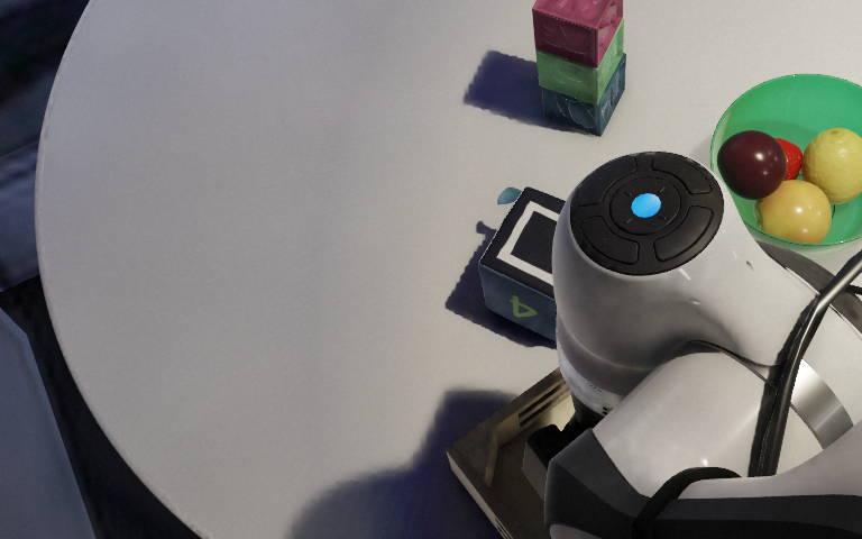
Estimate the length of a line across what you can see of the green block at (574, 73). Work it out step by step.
Real size ≈ 7.2 cm
Endpoints: (540, 86), (621, 57)
Size in pixels = sqrt((621 - 540)^2 + (86 - 57)^2) = 86 px
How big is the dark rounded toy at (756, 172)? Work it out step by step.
Real size ≈ 5.5 cm
Endpoints: (737, 133), (768, 196)
Size in pixels = sqrt((768 - 737)^2 + (196 - 133)^2) = 70 px
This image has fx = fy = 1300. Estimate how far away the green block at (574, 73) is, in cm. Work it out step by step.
Distance = focal length * real size / size in pixels = 1300 * 7.2 / 86 = 108.8 cm
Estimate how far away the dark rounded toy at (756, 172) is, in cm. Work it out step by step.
Distance = focal length * real size / size in pixels = 1300 * 5.5 / 70 = 102.1 cm
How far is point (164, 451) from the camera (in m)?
1.036
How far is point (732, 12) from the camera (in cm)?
115.6
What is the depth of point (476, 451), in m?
0.952
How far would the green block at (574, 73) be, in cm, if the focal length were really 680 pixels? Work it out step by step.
Distance = focal length * real size / size in pixels = 680 * 7.2 / 86 = 56.9 cm
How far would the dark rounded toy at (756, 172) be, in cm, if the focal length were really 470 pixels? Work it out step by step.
Distance = focal length * real size / size in pixels = 470 * 5.5 / 70 = 36.9 cm
